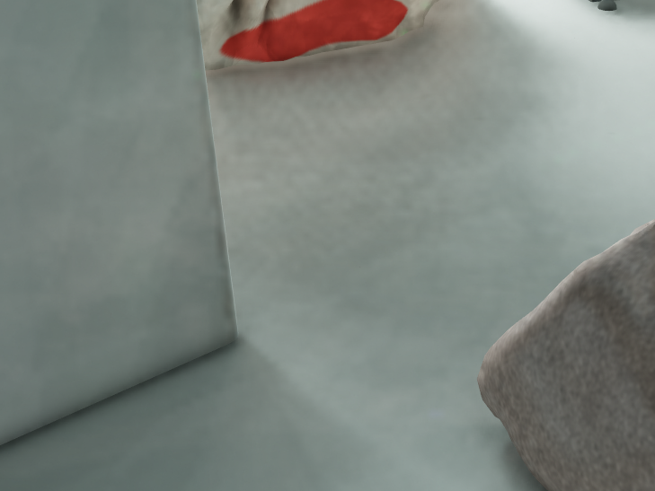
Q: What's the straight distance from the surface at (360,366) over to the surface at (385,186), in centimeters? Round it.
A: 17
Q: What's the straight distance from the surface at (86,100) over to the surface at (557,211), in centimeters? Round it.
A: 25
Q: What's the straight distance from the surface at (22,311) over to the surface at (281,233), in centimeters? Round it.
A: 18
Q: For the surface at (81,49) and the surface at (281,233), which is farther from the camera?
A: surface at (281,233)
